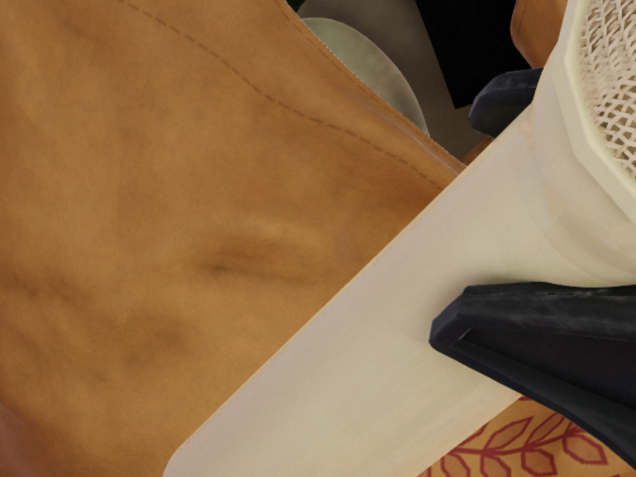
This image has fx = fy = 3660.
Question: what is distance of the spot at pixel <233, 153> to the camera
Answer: 38.9 inches

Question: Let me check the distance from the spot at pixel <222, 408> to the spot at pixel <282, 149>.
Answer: 13.4 inches

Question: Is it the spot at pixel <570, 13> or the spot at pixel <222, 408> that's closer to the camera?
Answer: the spot at pixel <570, 13>

